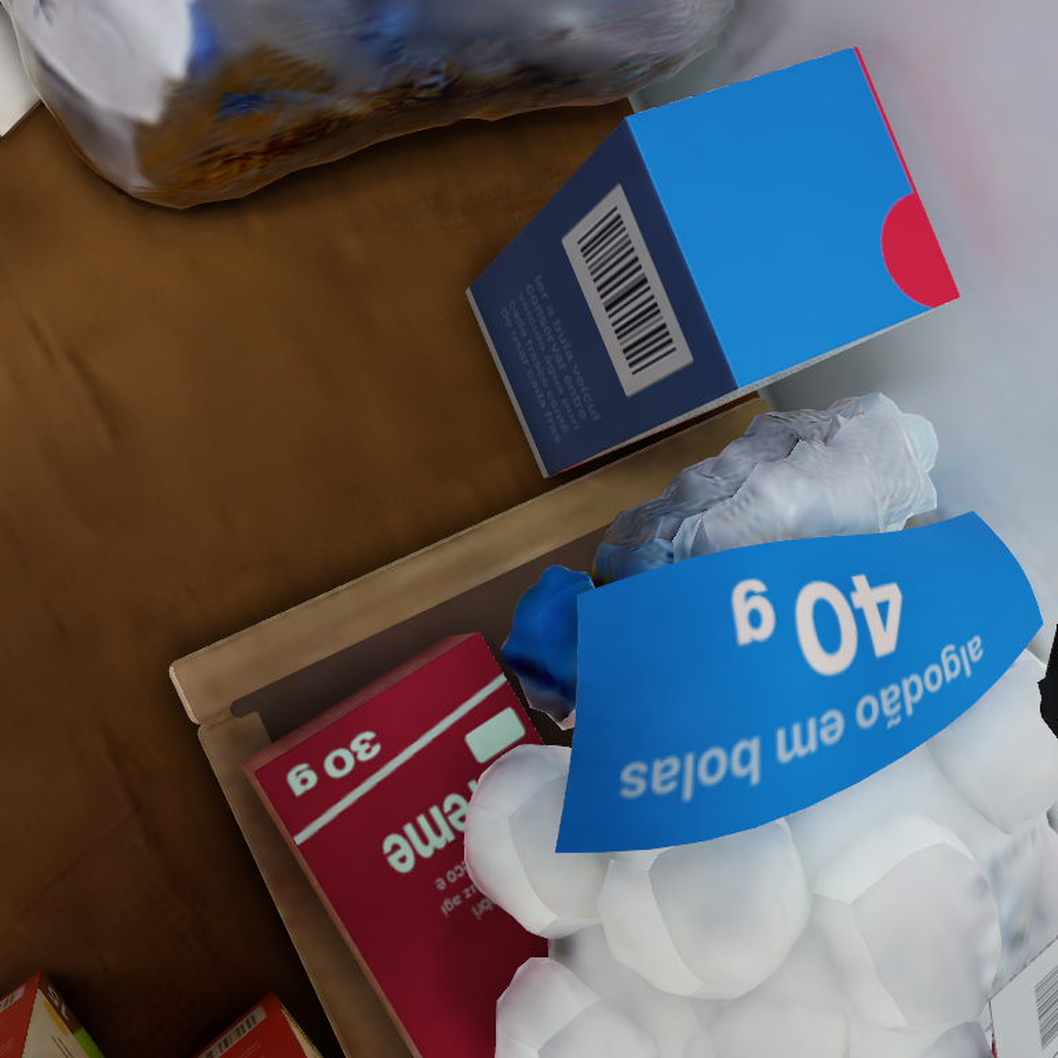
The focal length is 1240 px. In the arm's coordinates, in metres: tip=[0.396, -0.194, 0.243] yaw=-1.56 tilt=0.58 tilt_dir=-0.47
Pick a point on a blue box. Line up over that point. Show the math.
Blue box: pixel (583, 340)
Spot straight below the gripper: (242, 631)
Error right in the picture ≈ 0.060 m
Error up in the picture ≈ 0.063 m
Picture right, in the arm's axes = (cos(yaw), sin(yaw)) = (cos(-1.56), sin(-1.56)) = (0.011, -1.000)
Picture up, in the arm's axes = (-sin(yaw), cos(yaw)) = (1.000, 0.011)
Move = error right * picture right + error up * picture up = 0.060 * (0.011, -1.000) + 0.063 * (1.000, 0.011) = (0.064, -0.059) m
Goal = tip + move = (0.396, -0.194) + (0.064, -0.059) = (0.460, -0.253) m
Distance to move = sqrt(0.064^2 + (-0.059)^2) = 0.087 m
Lined up before the move (within 0.02 m)? 0.087 >= 0.02, so no
